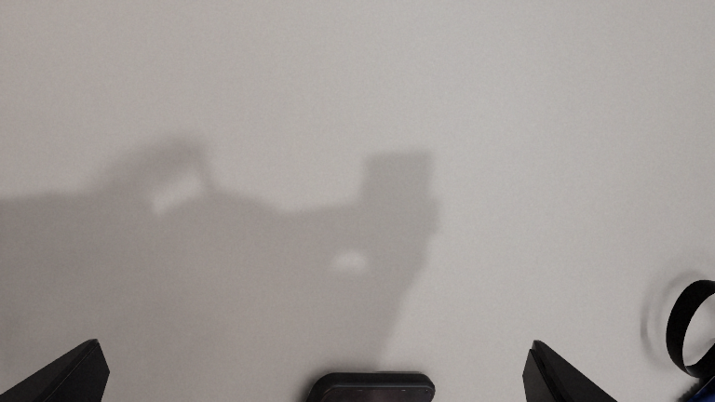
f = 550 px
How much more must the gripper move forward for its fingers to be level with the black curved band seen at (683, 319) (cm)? About 18.3 centimetres.
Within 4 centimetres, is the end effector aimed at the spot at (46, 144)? No.
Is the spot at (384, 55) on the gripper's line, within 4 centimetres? Yes.
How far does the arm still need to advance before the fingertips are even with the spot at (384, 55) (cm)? About 12.6 centimetres.
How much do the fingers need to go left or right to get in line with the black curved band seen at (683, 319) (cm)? 22.3 centimetres to the right.
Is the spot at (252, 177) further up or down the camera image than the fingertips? Up.
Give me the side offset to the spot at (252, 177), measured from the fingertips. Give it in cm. 3.0 centimetres to the left.
